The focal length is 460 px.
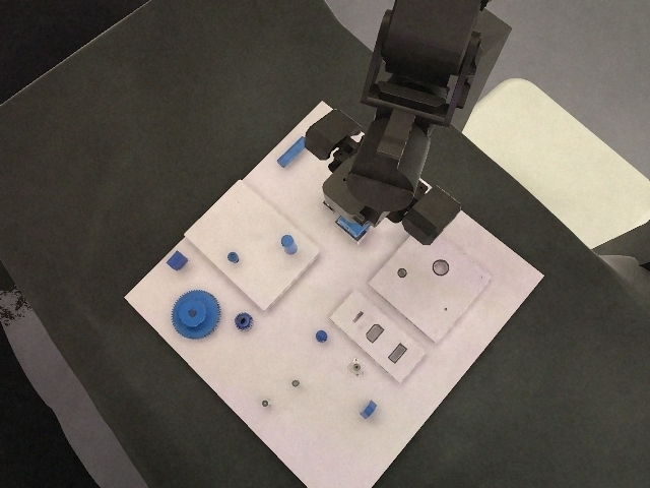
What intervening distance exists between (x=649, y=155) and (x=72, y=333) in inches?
62.91

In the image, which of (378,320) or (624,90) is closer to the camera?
(378,320)

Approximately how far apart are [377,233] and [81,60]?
533 millimetres

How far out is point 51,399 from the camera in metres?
1.310

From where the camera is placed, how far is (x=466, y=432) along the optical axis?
1.789ft

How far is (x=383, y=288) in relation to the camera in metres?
0.579

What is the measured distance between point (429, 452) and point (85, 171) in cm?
59.7

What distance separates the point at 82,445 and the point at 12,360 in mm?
318

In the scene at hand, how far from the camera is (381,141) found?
0.351m

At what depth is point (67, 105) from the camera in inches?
27.16

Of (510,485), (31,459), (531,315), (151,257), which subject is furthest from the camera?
(31,459)

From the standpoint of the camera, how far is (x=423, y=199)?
1.592 feet

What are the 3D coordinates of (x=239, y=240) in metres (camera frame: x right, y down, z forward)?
(-0.112, -0.005, 0.600)

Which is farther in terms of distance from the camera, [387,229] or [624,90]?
[624,90]

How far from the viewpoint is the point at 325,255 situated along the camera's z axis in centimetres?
60.2

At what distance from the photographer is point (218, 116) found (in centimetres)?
67.2

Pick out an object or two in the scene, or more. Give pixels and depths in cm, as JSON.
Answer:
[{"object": "thin blue rod", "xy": [295, 146], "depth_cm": 63.0}]

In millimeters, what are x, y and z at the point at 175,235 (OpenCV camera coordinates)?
(-205, -12, 628)
